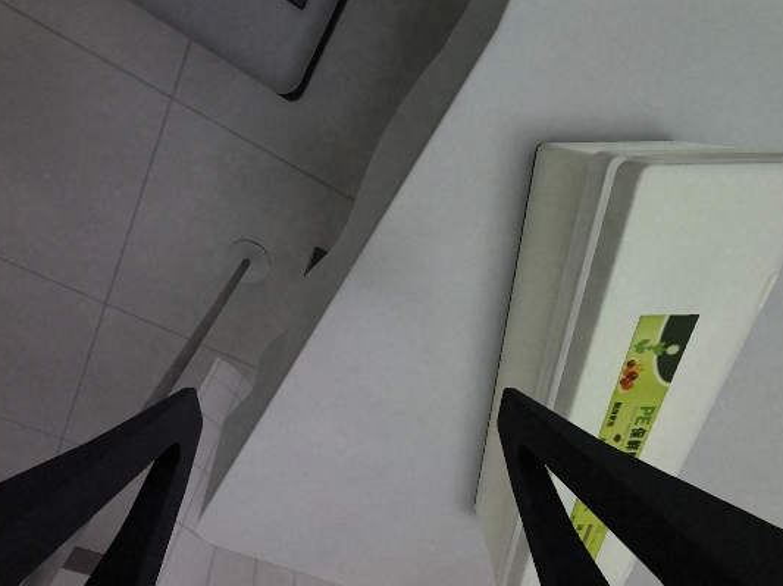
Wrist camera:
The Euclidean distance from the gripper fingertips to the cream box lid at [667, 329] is 17.1 centimeters.
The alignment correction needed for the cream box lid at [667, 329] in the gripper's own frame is 15.2 centimeters right and 2.2 centimeters down.
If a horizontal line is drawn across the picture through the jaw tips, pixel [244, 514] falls below it.
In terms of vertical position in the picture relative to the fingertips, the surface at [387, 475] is further down.
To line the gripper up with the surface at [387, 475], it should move 2.9 centimeters right and 23.7 centimeters down.
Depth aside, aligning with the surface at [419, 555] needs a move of 6.8 centimeters right and 36.2 centimeters down.
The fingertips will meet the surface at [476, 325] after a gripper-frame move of 9.1 centimeters right, 7.5 centimeters down and 16.5 centimeters forward.
